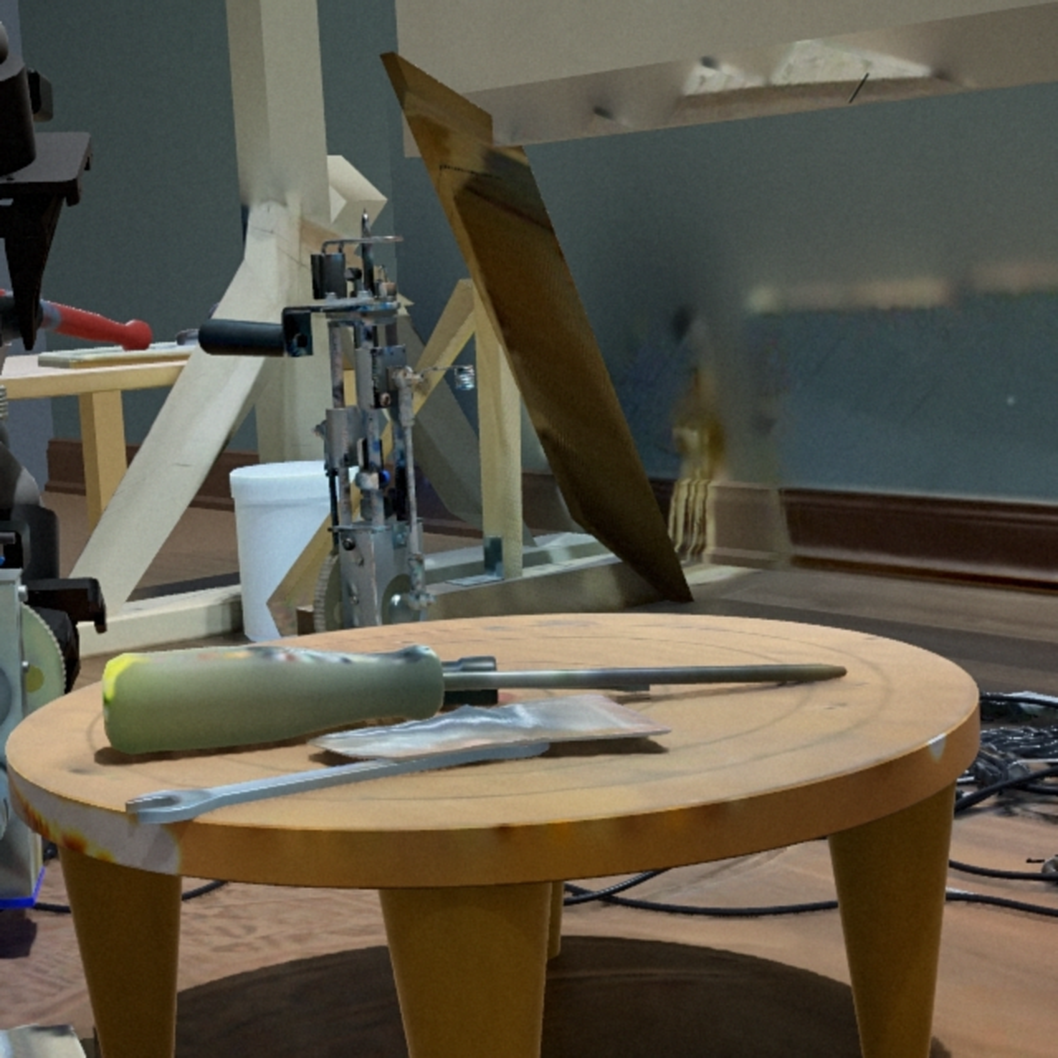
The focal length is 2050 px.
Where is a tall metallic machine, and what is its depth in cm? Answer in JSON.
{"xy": [377, 564], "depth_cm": 121.0}
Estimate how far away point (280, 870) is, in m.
0.587
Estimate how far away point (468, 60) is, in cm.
164.1
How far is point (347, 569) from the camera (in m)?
1.218
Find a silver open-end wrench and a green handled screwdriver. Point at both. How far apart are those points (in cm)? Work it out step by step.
Silver open-end wrench: pixel (141, 805), depth ~ 60.7 cm
Green handled screwdriver: pixel (174, 719), depth ~ 67.2 cm
Difference in the image plane ~ 1.9 cm
Depth difference = 67.2 - 60.7 = 6.5 cm
Straight-line distance = sqrt(difference in the image plane**2 + depth difference**2) = sqrt(1.9**2 + 6.5**2) = 6.8 cm
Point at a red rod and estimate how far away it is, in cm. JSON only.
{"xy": [101, 333], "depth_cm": 182.1}
